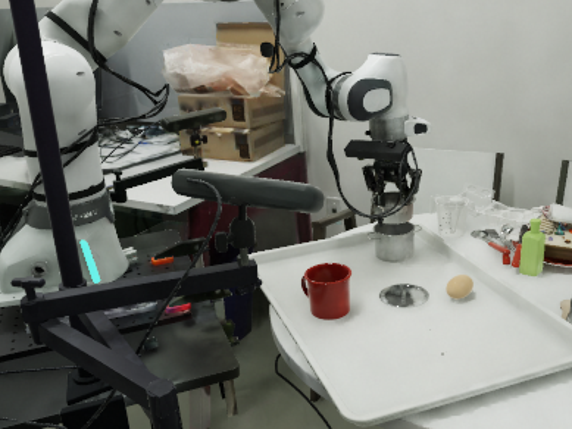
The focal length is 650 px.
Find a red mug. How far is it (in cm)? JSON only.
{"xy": [321, 279], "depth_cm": 129.1}
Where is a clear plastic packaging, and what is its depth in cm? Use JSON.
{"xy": [509, 216], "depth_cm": 161.9}
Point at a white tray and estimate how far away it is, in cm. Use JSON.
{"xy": [393, 372], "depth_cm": 106.5}
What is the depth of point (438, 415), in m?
0.964
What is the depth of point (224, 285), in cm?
75.6
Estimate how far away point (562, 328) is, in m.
1.119
